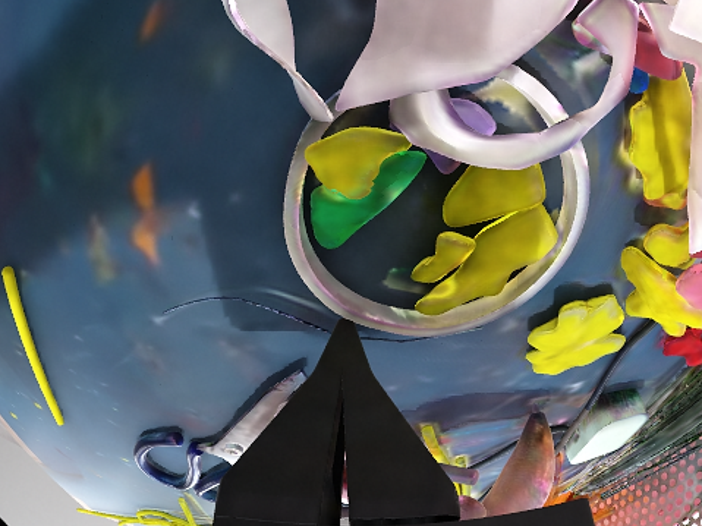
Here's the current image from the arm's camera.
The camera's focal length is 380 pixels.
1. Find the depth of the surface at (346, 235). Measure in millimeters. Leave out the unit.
107
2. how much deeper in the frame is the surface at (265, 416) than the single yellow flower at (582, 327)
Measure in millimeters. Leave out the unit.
38
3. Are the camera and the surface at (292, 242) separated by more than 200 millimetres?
no
